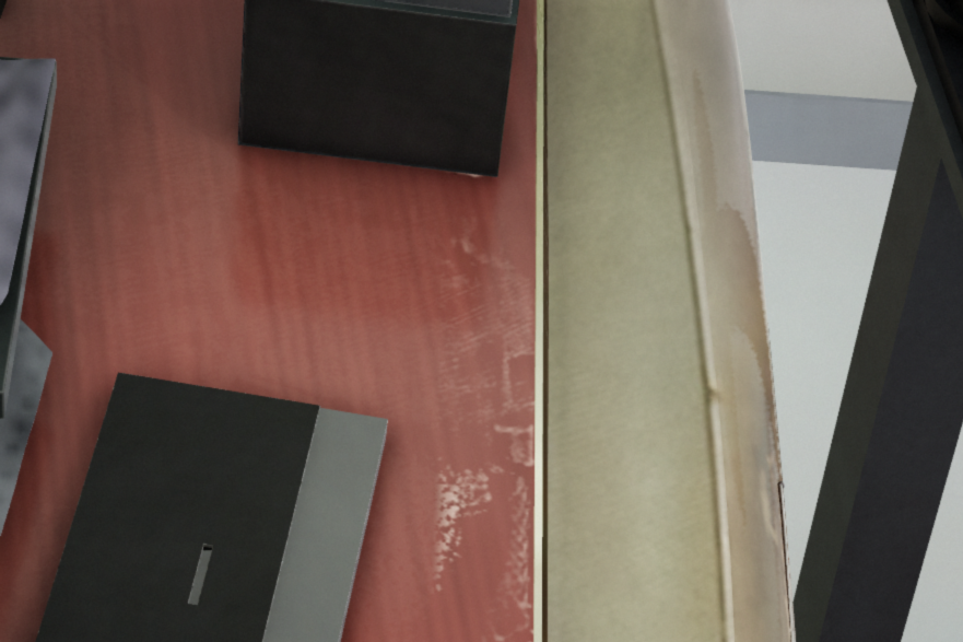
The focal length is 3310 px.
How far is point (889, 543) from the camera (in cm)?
153.8
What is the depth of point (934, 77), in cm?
129.8
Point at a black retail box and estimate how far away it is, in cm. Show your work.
Location: (321, 58)
Edges: (241, 56), (508, 88)
Size in the image = √((508 - 241)² + (88 - 56)²) = 269 px
True size ≈ 10.0 cm
Depth = focal length × true size / size in the image = 3310 × 10.0 / 269 = 123.0 cm
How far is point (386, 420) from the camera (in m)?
1.159
